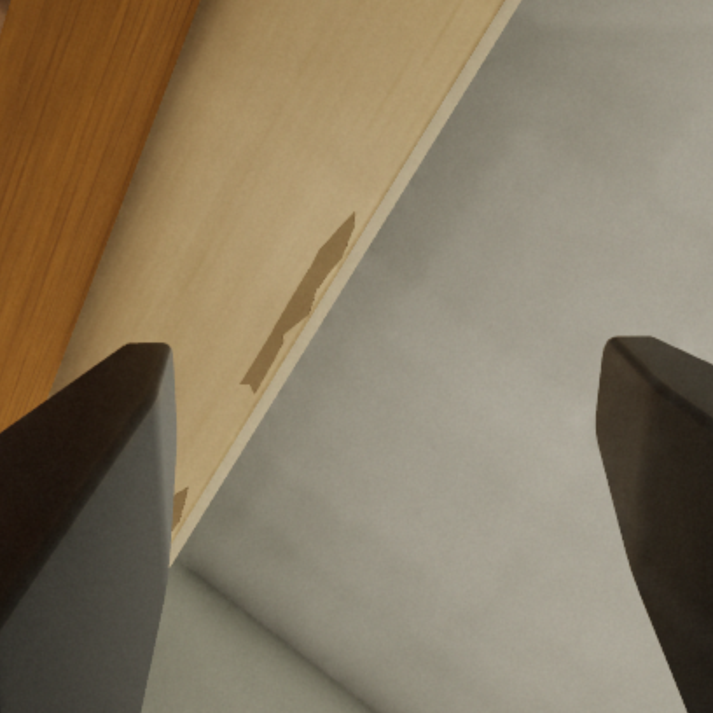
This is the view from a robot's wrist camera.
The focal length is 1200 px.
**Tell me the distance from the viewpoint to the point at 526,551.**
37 cm

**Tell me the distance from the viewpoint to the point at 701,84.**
31 cm

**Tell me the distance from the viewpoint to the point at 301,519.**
39 cm

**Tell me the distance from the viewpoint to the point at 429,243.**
34 cm

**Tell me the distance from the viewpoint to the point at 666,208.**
32 cm

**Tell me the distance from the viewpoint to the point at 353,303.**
36 cm

